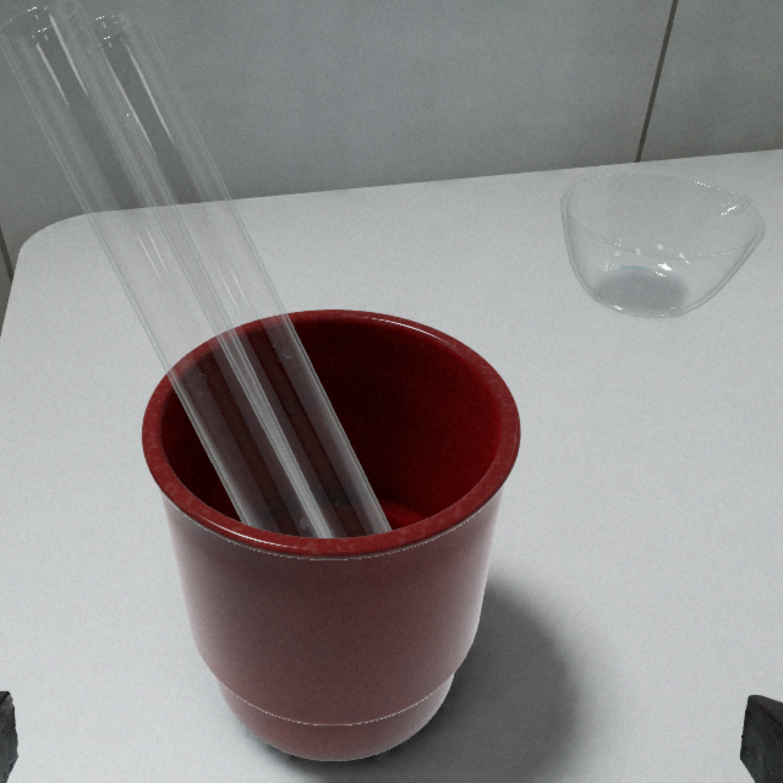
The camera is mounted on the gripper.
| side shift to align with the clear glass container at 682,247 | Right by 164 mm. |
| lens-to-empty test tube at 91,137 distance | 152 mm. |
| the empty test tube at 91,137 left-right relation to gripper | Left. |
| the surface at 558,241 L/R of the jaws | Right. |
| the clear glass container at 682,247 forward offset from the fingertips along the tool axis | 304 mm. |
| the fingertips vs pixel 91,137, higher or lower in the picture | Lower. |
